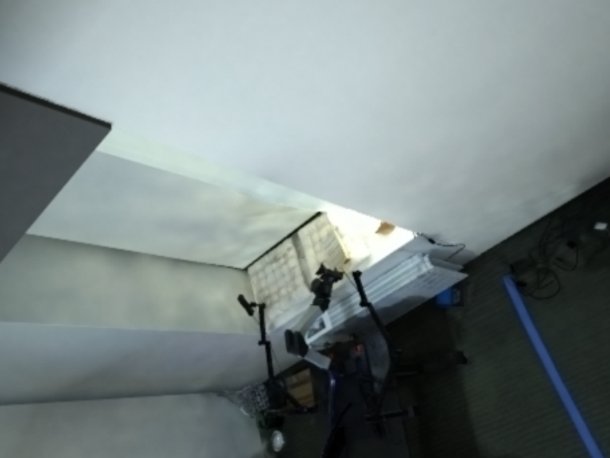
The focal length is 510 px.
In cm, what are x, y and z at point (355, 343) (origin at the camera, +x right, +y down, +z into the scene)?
(27.2, 60.3, 271.7)

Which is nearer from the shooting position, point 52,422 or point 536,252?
point 536,252

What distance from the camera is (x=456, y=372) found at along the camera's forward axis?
3.109m

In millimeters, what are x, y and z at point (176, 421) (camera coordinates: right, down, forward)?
(-896, 1350, 3746)

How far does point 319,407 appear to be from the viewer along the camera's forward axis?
283.7 centimetres

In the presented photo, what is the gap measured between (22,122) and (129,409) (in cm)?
266.2

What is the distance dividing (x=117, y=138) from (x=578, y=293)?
2404mm

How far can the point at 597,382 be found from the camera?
2564 mm

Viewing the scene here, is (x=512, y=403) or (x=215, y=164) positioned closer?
(x=215, y=164)

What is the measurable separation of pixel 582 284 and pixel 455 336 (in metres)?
0.823

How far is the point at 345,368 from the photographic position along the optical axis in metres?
2.735

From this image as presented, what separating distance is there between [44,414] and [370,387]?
196.8 centimetres

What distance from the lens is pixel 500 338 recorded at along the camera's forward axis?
295.5 centimetres

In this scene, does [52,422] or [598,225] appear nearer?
[598,225]

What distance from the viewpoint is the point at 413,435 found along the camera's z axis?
10.613ft

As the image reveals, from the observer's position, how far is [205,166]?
6.320ft

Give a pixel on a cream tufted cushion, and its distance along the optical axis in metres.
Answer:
(284, 271), 3.169 metres

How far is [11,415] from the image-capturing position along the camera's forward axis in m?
3.079
